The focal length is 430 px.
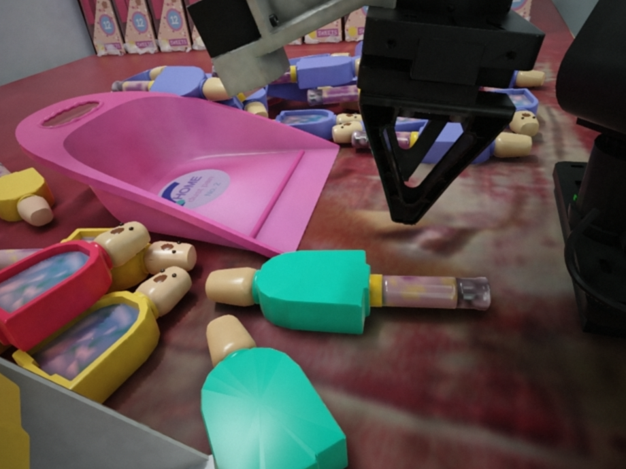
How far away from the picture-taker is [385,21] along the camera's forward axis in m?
0.156

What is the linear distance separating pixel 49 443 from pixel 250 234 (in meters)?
0.245

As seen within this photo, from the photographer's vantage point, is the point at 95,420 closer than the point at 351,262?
Yes

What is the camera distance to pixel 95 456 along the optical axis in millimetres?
158

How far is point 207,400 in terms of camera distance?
218 mm

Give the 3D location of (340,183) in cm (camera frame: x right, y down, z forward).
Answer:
(2.9, -5.4, 45.6)

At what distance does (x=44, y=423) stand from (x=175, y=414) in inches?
4.27

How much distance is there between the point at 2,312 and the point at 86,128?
24.3cm

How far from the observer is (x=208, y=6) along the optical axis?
19.4 cm

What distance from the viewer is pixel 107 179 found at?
0.358m

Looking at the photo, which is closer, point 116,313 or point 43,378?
point 43,378

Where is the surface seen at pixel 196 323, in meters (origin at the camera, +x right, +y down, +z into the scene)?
(-0.081, 0.062, 0.302)

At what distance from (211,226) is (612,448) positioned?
0.938 ft

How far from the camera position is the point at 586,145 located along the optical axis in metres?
0.479

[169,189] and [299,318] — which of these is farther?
[169,189]

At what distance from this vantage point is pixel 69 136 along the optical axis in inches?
16.00

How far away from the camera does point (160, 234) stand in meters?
0.402
